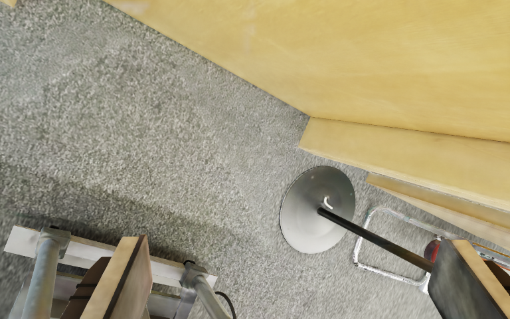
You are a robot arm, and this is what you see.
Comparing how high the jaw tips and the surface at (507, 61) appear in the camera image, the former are lower.
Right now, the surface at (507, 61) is 44.8 cm from the gripper tips.
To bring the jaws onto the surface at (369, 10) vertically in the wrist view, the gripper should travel 2.9 cm up.
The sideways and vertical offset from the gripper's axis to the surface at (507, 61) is 29.1 cm right and 2.3 cm down.
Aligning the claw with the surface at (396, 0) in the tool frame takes 14.8 cm right and 4.3 cm up.
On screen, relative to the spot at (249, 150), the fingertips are lower.
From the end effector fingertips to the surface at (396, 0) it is 38.0 cm.
